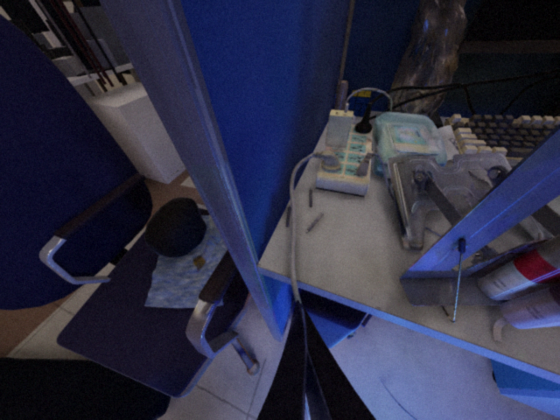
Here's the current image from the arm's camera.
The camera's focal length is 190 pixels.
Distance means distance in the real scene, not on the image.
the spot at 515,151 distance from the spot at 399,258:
340 millimeters
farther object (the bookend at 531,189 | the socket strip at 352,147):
The socket strip
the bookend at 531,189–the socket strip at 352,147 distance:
311 millimeters
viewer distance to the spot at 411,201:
297 millimeters
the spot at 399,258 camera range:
266 millimeters
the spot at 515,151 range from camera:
355 millimeters
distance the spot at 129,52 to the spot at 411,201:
355 millimeters
